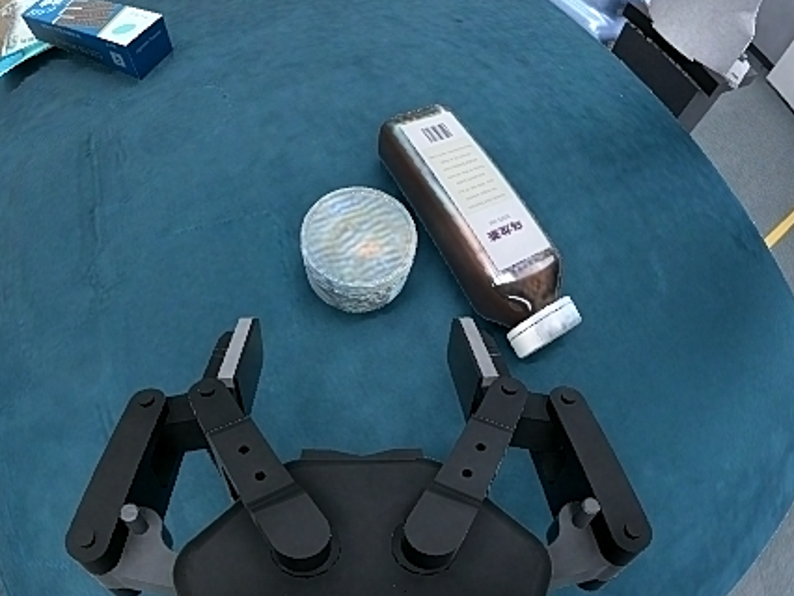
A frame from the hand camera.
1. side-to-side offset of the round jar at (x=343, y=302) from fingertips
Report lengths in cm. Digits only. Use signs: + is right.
-0.5
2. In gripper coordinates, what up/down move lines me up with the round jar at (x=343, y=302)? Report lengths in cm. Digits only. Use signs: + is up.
-1.9
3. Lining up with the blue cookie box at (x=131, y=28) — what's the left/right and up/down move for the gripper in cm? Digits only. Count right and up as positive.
(-19.5, 15.7)
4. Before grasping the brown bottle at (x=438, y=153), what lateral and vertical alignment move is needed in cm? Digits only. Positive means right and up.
(5.0, 5.2)
